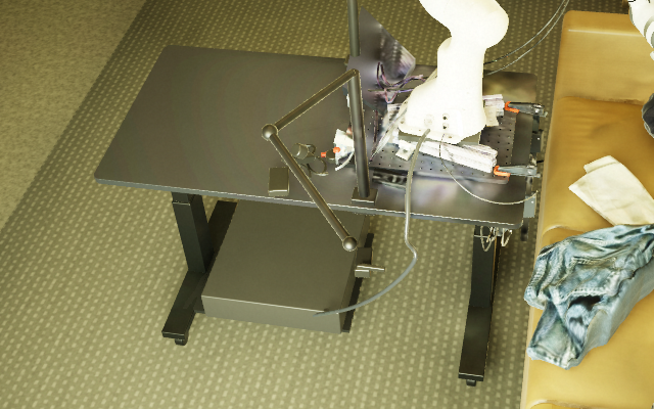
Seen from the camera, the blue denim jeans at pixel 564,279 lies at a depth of 242 centimetres.
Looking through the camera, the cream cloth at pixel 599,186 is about 273 centimetres away.
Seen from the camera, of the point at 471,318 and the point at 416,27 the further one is the point at 416,27.
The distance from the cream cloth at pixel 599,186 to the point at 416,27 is 161 centimetres.
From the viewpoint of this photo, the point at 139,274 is 322 centimetres away.
